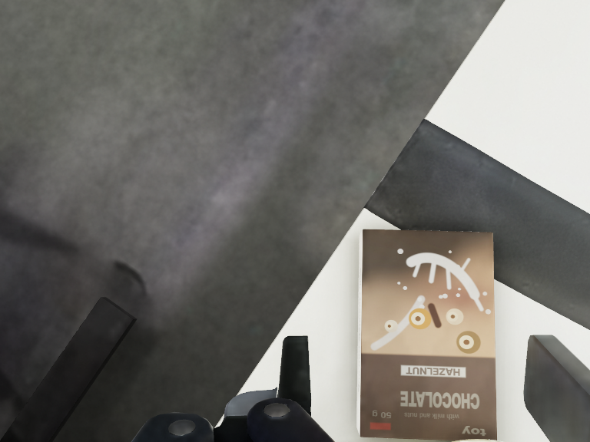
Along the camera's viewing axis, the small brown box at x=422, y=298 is 9 in out.
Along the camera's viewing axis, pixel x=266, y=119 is 42 in out.
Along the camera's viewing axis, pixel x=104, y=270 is 41 in out.
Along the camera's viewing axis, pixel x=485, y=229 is 10 in out.
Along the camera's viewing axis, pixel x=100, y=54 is 43 in out.
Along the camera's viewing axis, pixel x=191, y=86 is 43 in out.
